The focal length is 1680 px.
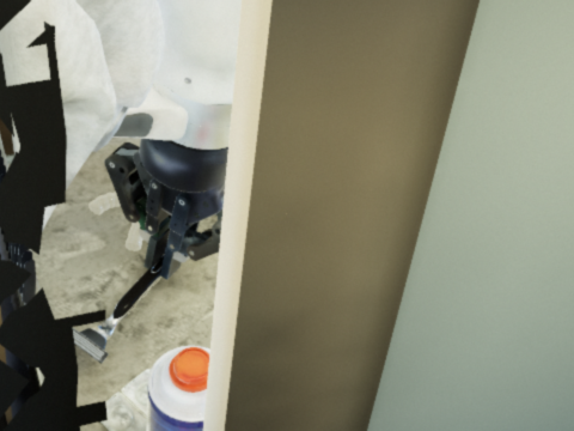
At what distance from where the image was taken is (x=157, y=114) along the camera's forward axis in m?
1.222

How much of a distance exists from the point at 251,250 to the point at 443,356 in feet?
0.592

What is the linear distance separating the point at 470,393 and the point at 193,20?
1.479ft

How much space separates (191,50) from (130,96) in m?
0.109

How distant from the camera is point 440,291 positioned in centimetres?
70.8

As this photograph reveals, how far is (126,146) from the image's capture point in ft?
4.446

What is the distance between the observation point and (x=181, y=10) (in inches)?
45.82

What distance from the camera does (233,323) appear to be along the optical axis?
65.2cm

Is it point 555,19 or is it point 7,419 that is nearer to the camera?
point 555,19

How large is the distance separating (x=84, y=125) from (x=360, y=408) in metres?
0.377

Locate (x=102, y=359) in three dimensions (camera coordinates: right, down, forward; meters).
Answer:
(-0.147, 0.114, 1.335)

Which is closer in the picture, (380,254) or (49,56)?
(49,56)

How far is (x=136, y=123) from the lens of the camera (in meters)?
1.228

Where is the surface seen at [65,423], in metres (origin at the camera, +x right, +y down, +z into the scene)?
(-0.092, 0.086, 0.697)

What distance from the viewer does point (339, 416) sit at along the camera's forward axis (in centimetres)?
74.2

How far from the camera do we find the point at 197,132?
1.232 m

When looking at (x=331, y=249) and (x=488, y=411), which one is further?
(x=488, y=411)
